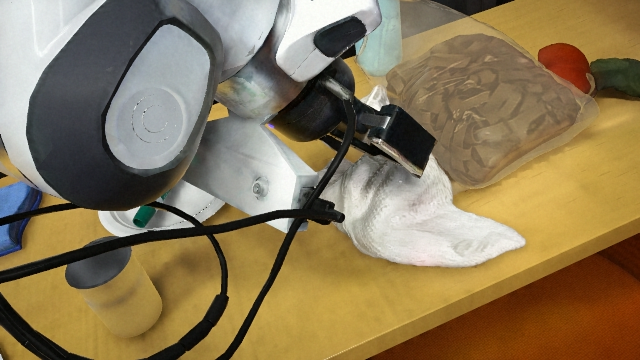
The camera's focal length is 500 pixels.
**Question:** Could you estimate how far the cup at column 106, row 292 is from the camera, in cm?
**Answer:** Approximately 42.1 cm.

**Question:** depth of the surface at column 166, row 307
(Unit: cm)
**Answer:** Approximately 49.0 cm.

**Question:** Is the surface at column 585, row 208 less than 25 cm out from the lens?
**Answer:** Nope.

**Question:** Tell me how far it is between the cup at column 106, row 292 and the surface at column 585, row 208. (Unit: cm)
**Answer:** Approximately 45.4 cm.

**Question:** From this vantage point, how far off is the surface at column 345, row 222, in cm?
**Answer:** Approximately 50.6 cm.

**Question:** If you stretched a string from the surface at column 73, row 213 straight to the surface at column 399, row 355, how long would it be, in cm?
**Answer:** Approximately 48.6 cm.

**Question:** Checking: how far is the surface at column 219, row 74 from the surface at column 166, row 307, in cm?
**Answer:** Approximately 30.4 cm.

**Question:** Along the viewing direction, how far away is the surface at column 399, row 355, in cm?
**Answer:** Approximately 73.3 cm.

